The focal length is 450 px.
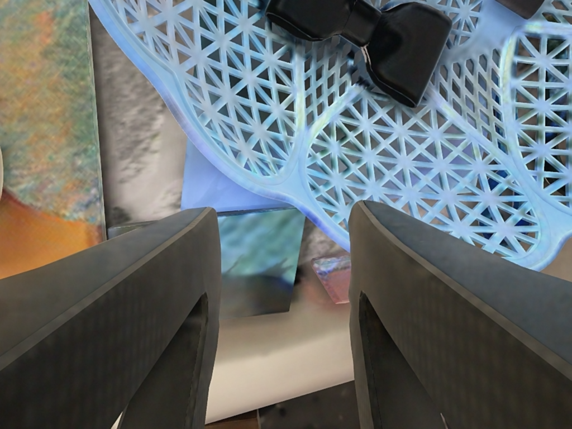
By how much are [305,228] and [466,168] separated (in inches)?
2.77

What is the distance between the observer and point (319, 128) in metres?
0.16

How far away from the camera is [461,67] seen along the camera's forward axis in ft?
0.59

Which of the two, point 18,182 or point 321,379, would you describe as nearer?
point 18,182

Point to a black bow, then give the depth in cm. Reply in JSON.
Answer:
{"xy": [403, 61], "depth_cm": 16.3}

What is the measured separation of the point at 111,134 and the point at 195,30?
7.4cm

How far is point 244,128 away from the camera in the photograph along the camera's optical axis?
0.441 ft

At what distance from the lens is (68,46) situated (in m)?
0.17

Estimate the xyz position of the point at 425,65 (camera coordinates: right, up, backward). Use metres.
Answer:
(0.051, 0.055, -0.165)

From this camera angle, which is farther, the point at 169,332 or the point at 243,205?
the point at 243,205

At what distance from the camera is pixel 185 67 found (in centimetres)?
12.4

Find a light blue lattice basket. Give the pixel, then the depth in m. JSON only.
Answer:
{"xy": [296, 180], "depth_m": 0.137}

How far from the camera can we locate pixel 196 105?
11.8 cm

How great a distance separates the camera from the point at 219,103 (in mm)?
131

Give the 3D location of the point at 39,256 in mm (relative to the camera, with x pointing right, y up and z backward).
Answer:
(-97, -16, -177)

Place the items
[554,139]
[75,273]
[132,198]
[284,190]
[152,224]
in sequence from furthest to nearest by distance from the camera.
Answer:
[132,198] → [554,139] → [284,190] → [152,224] → [75,273]

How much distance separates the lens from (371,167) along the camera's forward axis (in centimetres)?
15.8

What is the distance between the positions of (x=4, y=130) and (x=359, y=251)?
162 mm

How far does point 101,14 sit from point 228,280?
11.8 centimetres
